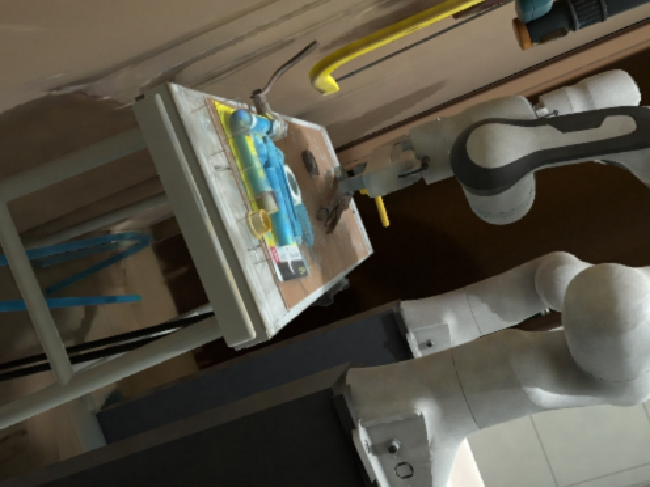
### At what distance from the camera does the yellow hacksaw at (319, 70) appear?
[a] 82.4 centimetres [b] 51.8 centimetres
[a]

### How do the metal ball valve at (277, 122) and the black bar at (33, 371) compare, which is closer to the camera?
[a] the black bar [b] the metal ball valve
[b]

### From this vantage point, how far off is the point at (505, 17)?
[a] 271.2 centimetres [b] 127.3 centimetres
[b]

### Which sits in front relative to the camera, the point at (434, 335) or the dark locking pliers at (329, 204)?
[a] the dark locking pliers at (329, 204) [b] the point at (434, 335)
[a]

### In the actual world, the dark locking pliers at (329, 204) is how far from the yellow package card at (236, 159)?
[a] 39.2 centimetres [b] 66.8 centimetres
[a]

### What depth would a depth sensor at the camera report for the point at (633, 348)?
[a] 30.8 centimetres [b] 49.3 centimetres [c] 126.4 centimetres [d] 79.0 centimetres
[d]

### Between the point at (450, 117) and the yellow package card at (236, 159), which is nearer the lens?
[a] the point at (450, 117) [b] the yellow package card at (236, 159)
[b]

